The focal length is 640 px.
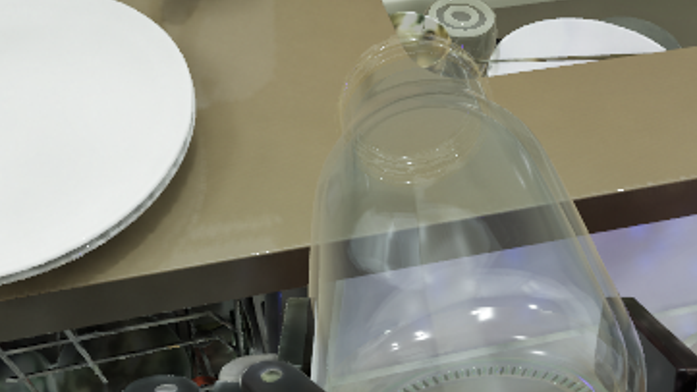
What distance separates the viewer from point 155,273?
0.965 feet

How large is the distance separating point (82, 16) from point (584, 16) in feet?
2.032

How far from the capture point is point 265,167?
0.338m

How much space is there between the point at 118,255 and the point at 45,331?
59mm

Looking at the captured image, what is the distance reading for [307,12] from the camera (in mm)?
419

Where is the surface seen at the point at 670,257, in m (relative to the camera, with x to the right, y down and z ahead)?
(0.223, 0.045, 0.465)

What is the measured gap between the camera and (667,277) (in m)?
0.492

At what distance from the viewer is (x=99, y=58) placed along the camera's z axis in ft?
1.163

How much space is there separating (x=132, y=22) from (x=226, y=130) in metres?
0.082

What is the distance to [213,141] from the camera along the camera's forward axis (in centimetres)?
34.6

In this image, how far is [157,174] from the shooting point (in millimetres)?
290

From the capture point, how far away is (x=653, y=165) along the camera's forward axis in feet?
1.175

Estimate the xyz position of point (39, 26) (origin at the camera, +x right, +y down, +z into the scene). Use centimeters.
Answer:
(-17.7, -9.6, 36.6)

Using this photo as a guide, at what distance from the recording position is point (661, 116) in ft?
1.252

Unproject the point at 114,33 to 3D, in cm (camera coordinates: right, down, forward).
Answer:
(-13.1, -8.9, 36.1)
